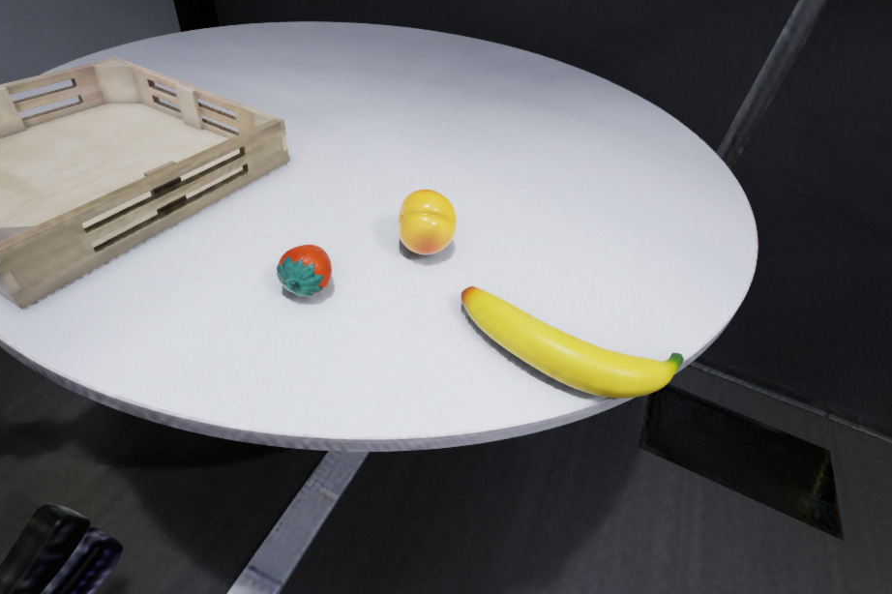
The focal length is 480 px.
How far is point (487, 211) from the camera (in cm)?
54.2
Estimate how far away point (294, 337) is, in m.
0.378
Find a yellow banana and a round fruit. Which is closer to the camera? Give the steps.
Yellow banana: at (518, 337), depth ≈ 36.4 cm
Round fruit: at (437, 219), depth ≈ 43.2 cm
Depths: 36.4 < 43.2
Answer: yellow banana
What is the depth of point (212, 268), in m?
0.426
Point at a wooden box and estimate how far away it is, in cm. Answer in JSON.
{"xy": [34, 206], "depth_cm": 45.3}
